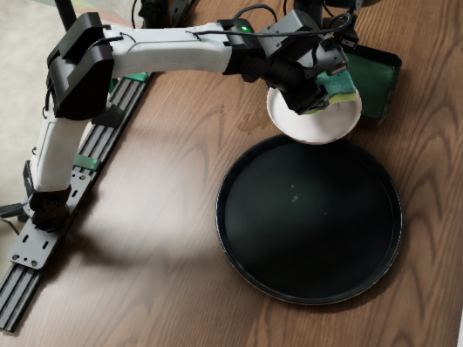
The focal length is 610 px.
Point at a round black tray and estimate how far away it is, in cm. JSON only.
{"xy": [323, 243], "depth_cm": 115.5}
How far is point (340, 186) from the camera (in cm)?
122.2
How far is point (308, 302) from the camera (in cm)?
107.1
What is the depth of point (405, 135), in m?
1.29
